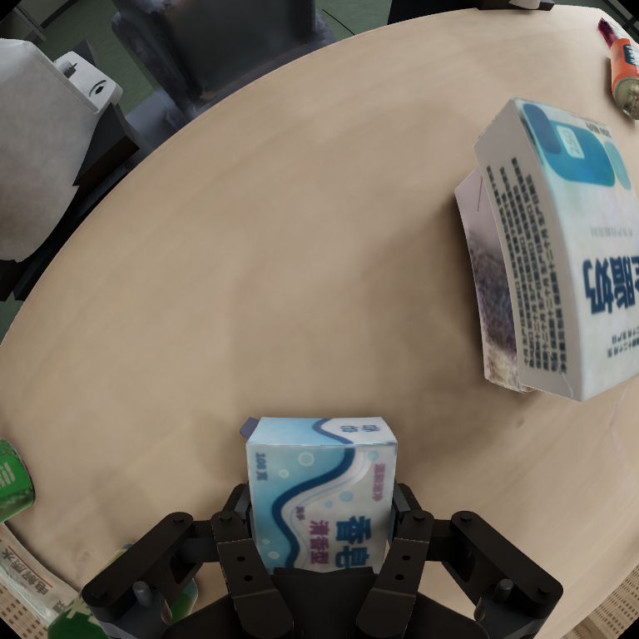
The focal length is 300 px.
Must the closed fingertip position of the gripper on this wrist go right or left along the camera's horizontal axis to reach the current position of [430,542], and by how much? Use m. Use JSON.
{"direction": "right", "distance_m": 0.041}

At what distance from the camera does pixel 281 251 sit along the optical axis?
14.6 cm

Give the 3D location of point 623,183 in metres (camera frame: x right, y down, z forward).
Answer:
(0.121, -0.054, 0.066)

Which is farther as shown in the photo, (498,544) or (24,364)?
(24,364)

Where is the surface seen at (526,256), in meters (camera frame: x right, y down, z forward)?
(0.073, -0.022, 0.088)

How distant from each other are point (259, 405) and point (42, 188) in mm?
184

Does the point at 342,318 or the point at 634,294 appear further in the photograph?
the point at 342,318

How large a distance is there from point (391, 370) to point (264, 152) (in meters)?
0.135

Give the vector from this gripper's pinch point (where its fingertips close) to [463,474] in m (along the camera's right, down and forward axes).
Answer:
(0.082, -0.001, 0.006)

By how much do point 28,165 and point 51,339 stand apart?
4.47 inches

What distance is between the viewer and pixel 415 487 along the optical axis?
14.3cm

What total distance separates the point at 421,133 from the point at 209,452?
0.216 m

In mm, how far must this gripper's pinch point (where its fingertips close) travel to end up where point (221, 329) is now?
99

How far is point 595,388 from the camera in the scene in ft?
0.217

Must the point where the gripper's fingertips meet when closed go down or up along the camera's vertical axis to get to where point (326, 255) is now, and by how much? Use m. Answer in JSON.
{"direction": "up", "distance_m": 0.121}

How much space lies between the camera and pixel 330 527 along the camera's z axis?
108mm

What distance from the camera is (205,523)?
96mm

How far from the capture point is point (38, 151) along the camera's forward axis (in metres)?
0.098

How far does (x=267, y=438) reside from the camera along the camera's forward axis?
115 mm

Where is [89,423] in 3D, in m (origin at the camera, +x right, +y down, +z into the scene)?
(-0.147, 0.066, 0.145)

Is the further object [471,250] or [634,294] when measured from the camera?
[471,250]

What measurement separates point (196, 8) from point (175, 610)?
1.578ft

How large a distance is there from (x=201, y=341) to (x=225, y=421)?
0.043 m

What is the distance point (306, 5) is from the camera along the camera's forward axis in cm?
22.4

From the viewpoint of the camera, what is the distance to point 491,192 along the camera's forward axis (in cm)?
10.1
